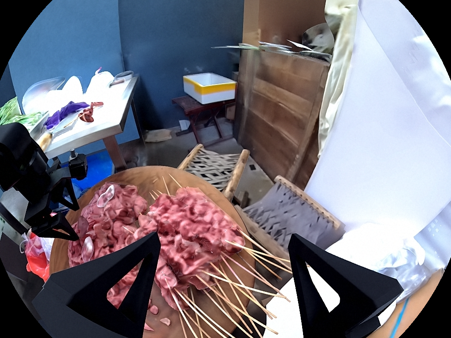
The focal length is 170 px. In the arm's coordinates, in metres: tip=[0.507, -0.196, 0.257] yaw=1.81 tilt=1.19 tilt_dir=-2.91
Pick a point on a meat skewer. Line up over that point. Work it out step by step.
Meat skewer: pixel (165, 281)
Going straight down, the gripper lands at: (222, 282)
Offset right in the picture ≈ -0.079 m
Offset up in the picture ≈ -0.013 m
Picture right, in the arm's axes = (cos(yaw), sin(yaw)) = (cos(1.81), sin(1.81)) = (-0.237, 0.972)
Picture up, in the arm's axes = (-sin(yaw), cos(yaw)) = (-0.972, -0.237)
Move = offset right · picture right + offset up · picture up = -0.079 · (-0.237, 0.972) + (-0.013) · (-0.972, -0.237) = (0.031, -0.074) m
New position = tip + move = (0.507, -0.196) + (0.031, -0.074) = (0.538, -0.270) m
Length of the move = √(0.031² + (-0.074)²) = 0.080 m
Lined up already (within 0.02 m)? 0.080 ≥ 0.02, so no
